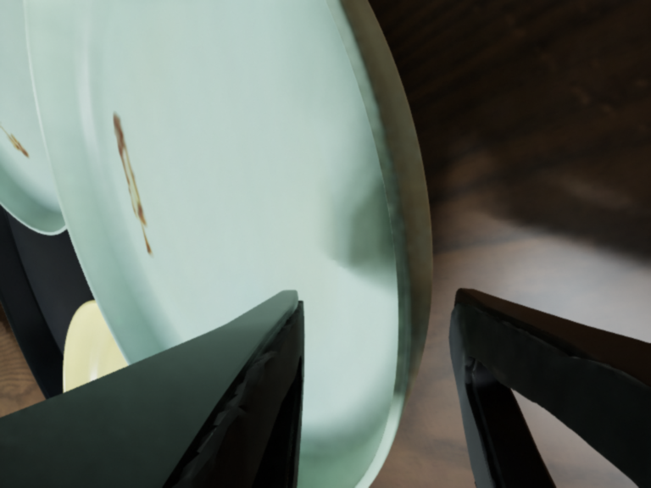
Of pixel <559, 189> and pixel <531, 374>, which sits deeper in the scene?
pixel <559, 189>
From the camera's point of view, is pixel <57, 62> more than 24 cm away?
nope
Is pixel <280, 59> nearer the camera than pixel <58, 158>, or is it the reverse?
pixel <280, 59>
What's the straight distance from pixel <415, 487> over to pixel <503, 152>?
11.8 cm
